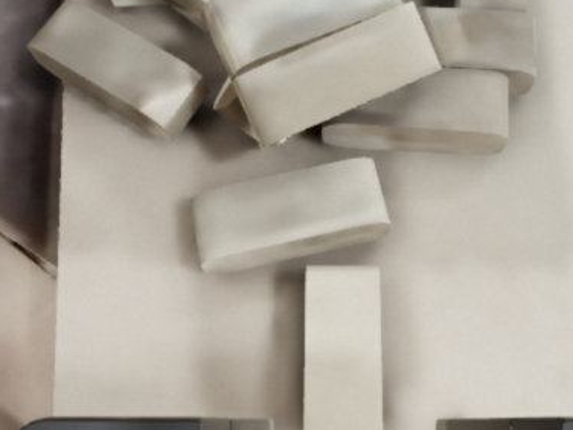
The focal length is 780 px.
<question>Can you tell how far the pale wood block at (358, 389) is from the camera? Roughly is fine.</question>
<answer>Depth: 23 cm.</answer>
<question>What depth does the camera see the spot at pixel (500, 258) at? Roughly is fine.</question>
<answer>Approximately 26 cm.</answer>
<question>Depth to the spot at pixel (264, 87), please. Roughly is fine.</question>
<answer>That's 24 cm.</answer>
